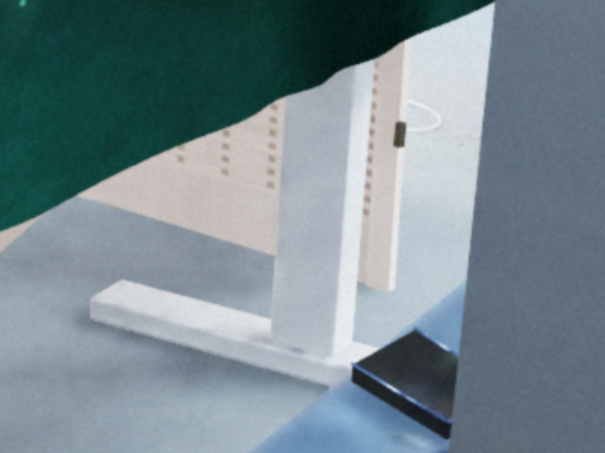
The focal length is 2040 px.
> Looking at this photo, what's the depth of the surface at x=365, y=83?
2.14 m
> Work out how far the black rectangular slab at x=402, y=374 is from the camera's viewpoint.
1.54 m
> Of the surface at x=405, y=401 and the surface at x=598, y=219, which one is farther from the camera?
the surface at x=405, y=401
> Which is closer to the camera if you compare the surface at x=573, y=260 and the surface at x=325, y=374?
the surface at x=573, y=260
